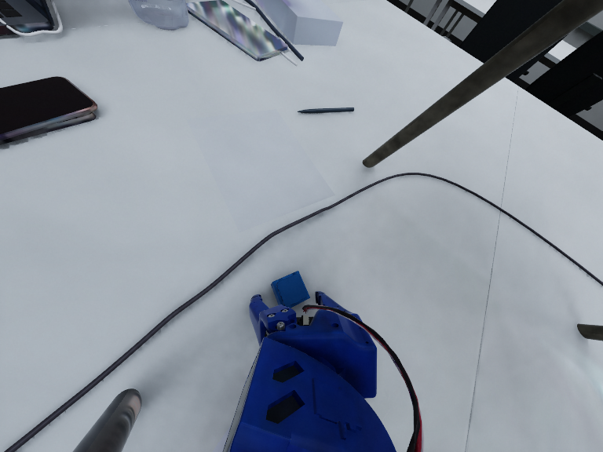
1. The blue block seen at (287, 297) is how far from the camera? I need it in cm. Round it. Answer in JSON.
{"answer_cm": 18}
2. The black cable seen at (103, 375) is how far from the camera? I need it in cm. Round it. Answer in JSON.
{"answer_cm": 14}
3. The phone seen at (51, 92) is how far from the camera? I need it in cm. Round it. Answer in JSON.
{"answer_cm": 23}
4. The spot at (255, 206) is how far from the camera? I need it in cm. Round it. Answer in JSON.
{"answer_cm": 24}
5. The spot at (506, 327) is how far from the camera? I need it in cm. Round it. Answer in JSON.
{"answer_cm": 26}
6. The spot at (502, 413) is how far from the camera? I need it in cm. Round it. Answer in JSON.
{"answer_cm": 21}
